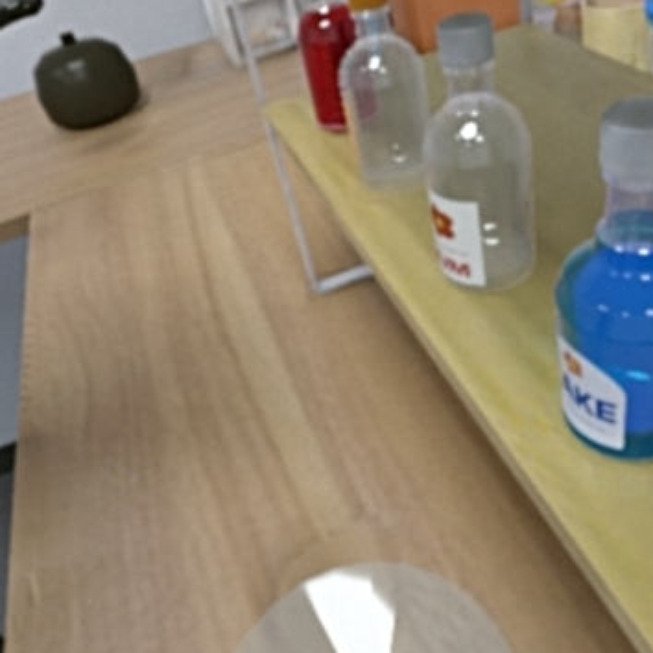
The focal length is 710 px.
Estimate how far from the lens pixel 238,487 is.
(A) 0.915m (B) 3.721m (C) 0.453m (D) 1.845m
(C) 0.453m
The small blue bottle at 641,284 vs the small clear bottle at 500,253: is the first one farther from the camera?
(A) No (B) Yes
(A) No
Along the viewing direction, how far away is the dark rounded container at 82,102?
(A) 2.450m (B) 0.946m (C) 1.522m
(B) 0.946m
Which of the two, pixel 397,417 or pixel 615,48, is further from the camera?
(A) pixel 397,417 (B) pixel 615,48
(B) pixel 615,48
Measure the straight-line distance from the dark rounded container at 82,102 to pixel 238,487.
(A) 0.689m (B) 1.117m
(A) 0.689m
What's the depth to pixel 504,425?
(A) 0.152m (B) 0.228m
(B) 0.228m
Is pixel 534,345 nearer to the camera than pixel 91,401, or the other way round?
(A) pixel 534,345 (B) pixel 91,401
(A) pixel 534,345
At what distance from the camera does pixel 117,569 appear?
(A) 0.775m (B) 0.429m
(B) 0.429m
